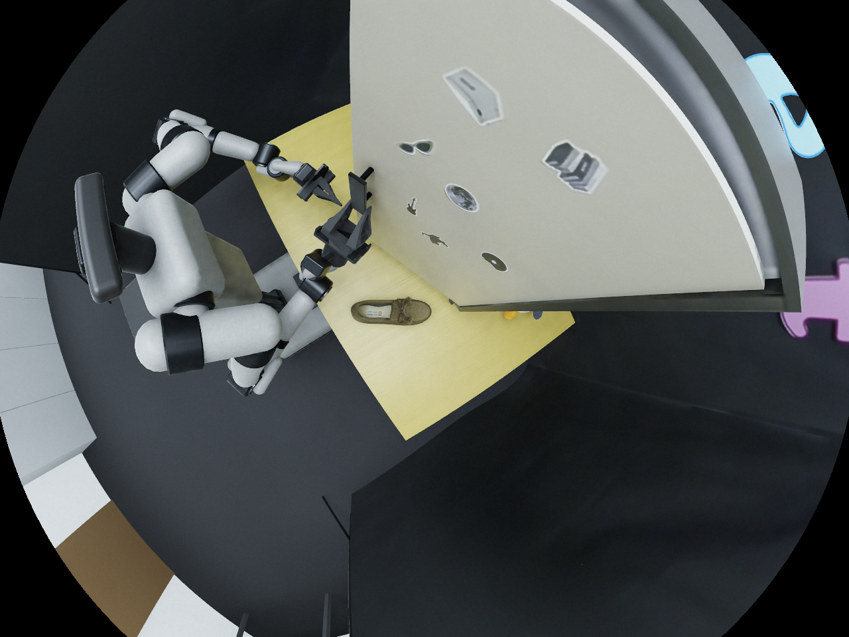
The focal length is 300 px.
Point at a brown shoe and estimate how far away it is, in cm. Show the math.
Location: (406, 316)
Endpoints: (351, 311), (431, 311)
Size in pixels = 431 - 351 = 80 px
True size ≈ 25.2 cm
Depth = focal length × true size / size in pixels = 300 × 25.2 / 80 = 94.5 cm
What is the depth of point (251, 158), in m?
0.60
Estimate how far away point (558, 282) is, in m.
0.36
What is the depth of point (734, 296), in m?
0.14
